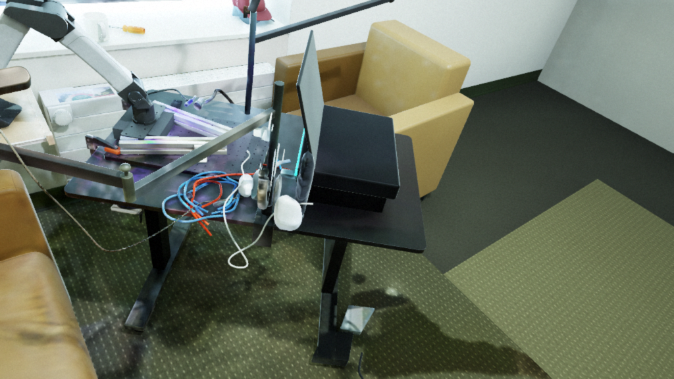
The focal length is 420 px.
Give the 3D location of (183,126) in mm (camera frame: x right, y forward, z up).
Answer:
(-513, 1416, 212)

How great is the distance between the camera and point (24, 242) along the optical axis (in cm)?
128.4

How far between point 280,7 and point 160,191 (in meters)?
1.419

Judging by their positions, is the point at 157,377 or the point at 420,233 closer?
the point at 420,233

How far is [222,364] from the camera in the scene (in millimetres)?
1599

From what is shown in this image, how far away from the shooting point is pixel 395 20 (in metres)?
2.337

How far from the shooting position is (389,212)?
1302 millimetres

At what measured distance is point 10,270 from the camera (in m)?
1.230

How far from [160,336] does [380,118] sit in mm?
1171

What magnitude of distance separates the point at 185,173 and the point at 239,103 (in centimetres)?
97.4

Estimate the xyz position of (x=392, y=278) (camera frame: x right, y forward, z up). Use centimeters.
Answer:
(27.2, 207.2, -43.5)

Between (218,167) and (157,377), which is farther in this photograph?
(157,377)

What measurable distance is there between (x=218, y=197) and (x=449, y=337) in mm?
1247

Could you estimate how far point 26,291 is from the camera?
117.9cm

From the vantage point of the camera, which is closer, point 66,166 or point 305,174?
point 66,166

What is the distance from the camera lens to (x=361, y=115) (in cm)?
145.4

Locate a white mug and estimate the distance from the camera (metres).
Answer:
(95, 23), 1.658 metres

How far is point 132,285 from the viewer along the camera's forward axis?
1.777 m
